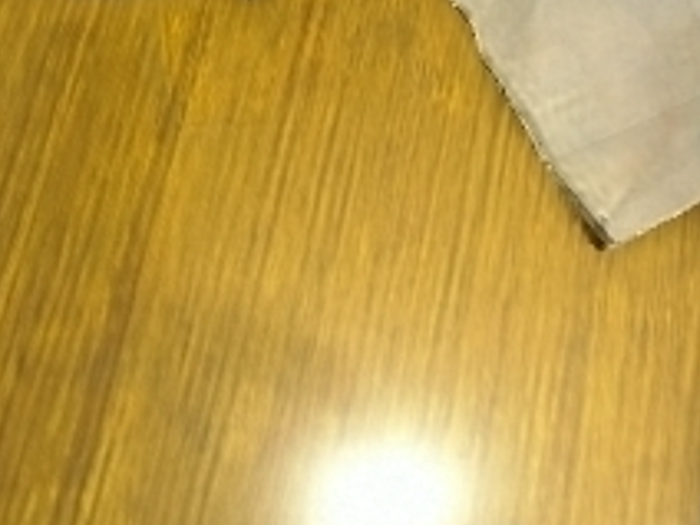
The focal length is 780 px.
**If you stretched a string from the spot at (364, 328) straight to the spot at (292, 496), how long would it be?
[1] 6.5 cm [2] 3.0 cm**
[1] 6.5 cm

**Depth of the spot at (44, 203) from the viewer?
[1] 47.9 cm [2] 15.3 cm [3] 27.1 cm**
[3] 27.1 cm

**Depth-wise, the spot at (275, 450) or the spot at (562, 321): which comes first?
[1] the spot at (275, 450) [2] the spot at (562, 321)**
[1] the spot at (275, 450)

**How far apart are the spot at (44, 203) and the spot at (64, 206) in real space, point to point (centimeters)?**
0.7 cm

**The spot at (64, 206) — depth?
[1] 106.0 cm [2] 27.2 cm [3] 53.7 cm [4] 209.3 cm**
[2] 27.2 cm

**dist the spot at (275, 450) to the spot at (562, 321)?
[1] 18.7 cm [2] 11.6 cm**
[2] 11.6 cm

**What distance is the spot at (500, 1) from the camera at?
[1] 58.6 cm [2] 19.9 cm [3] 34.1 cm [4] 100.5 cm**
[3] 34.1 cm

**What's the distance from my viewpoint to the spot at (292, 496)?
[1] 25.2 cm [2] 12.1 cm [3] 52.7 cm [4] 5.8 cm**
[1] 25.2 cm

